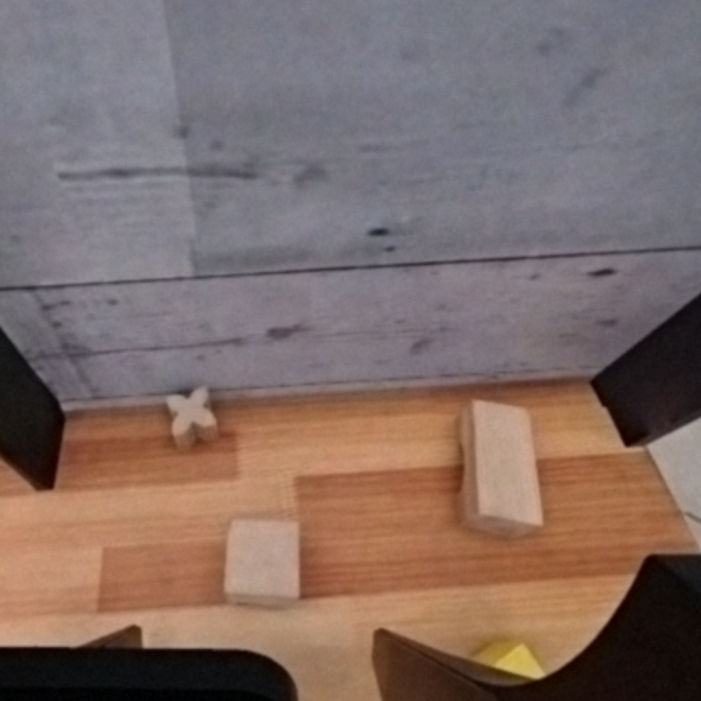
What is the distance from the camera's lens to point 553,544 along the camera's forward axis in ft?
0.936

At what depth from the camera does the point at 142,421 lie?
27.1 centimetres

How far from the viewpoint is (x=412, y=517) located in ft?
0.908

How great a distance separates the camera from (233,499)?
261 mm

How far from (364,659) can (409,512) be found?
7.2cm

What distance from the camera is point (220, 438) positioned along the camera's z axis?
27.6 centimetres

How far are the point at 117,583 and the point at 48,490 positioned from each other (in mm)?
64

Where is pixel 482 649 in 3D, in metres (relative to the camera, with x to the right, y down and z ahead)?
(0.054, 0.142, 0.252)

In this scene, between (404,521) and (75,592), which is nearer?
(75,592)

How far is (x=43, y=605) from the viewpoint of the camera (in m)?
0.215

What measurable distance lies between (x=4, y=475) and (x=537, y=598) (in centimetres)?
28.6

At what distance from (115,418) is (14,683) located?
0.267 m

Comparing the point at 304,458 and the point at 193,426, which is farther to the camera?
the point at 304,458

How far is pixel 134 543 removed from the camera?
23.8 centimetres

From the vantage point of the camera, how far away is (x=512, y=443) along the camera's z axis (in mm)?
277

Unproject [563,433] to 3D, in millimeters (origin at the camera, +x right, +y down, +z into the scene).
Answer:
(114, 51, 321)
